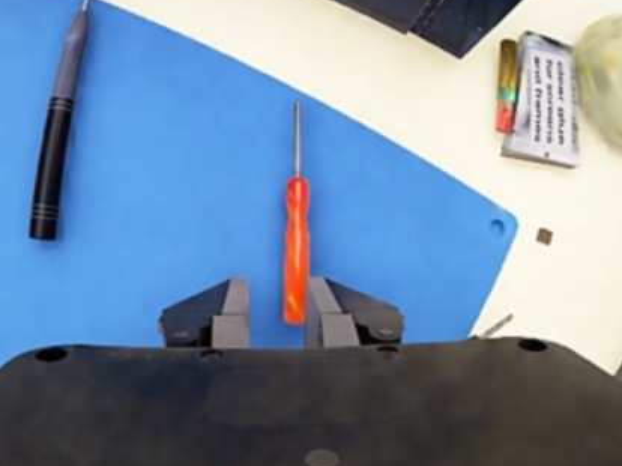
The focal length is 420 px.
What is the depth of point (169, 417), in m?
0.038
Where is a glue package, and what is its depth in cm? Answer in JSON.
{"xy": [544, 68], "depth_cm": 17.4}
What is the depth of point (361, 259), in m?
0.172
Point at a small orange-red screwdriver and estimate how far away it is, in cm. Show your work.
Position in the image: (296, 278)
Endpoints: (296, 101), (296, 324)
Span in the image = 324 − 101 = 223 px
Real span ≈ 9.2 cm
Depth = focal length × real span / span in the image = 420 × 9.2 / 223 = 17.3 cm
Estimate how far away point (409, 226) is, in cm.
17.3
